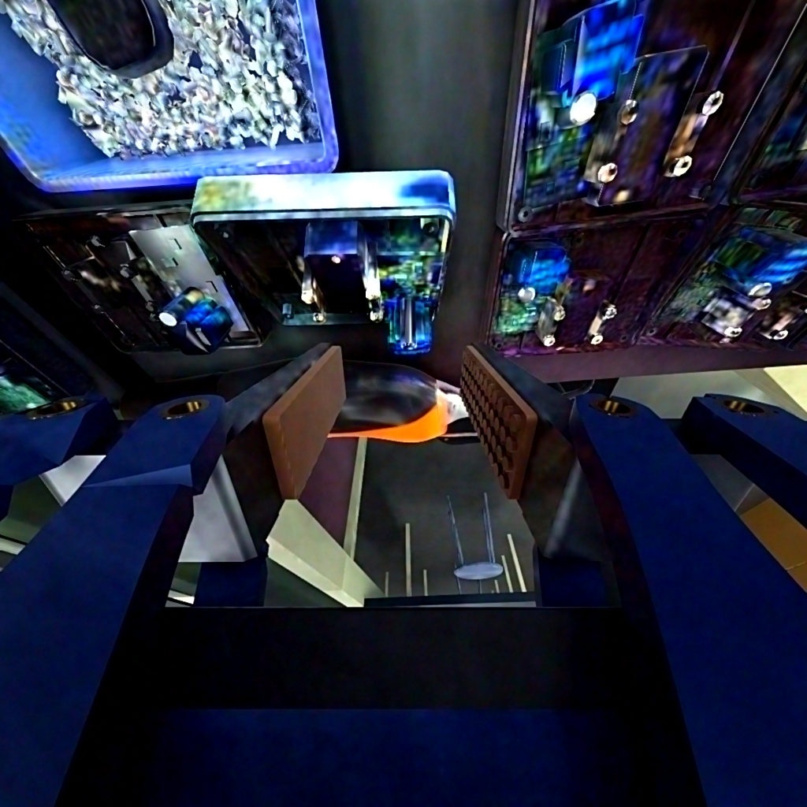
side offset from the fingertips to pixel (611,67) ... Right 62 millimeters
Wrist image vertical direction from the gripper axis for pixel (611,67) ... Up
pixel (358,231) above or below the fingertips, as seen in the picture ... Above
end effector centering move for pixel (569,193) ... Right 72 millimeters, up 64 millimeters
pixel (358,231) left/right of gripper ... Left
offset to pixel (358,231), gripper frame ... Left 16 millimeters, up 47 millimeters, forward 23 millimeters
